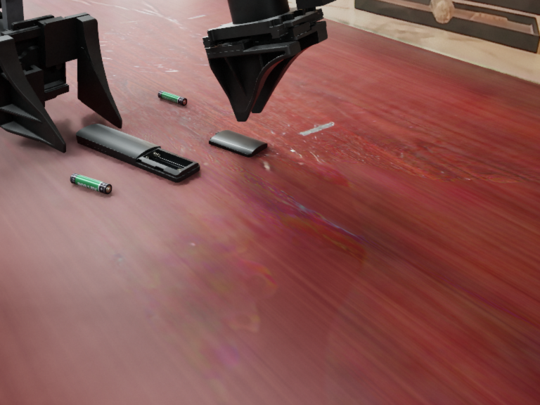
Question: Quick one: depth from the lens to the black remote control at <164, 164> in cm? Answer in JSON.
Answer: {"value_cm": 56.4}

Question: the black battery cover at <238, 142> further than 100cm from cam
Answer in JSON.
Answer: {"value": false}

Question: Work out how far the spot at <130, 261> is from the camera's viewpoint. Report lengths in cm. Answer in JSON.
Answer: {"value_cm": 43.6}

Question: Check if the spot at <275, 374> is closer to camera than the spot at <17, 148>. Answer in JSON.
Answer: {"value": true}

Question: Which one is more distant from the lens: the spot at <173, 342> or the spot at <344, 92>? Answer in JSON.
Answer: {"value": "spot at <344, 92>"}

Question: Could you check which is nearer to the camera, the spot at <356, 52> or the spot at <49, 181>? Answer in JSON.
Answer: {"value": "spot at <49, 181>"}

